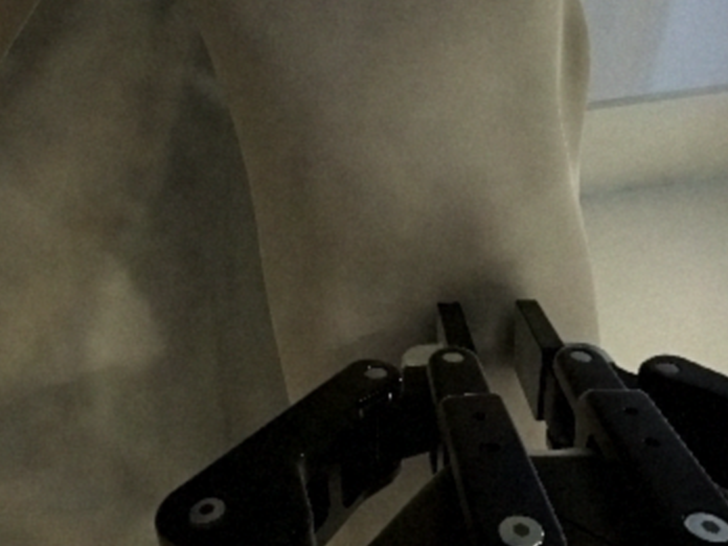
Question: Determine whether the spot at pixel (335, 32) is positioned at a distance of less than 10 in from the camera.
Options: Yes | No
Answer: Yes

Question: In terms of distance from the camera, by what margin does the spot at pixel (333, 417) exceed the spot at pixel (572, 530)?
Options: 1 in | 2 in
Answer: 1 in

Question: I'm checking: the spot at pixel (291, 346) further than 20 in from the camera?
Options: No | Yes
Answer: No

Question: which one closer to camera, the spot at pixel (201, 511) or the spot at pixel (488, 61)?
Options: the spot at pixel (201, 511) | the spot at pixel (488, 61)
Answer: the spot at pixel (201, 511)

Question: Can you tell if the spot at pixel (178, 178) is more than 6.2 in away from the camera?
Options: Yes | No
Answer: Yes

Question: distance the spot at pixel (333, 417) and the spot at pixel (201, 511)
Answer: 1 in

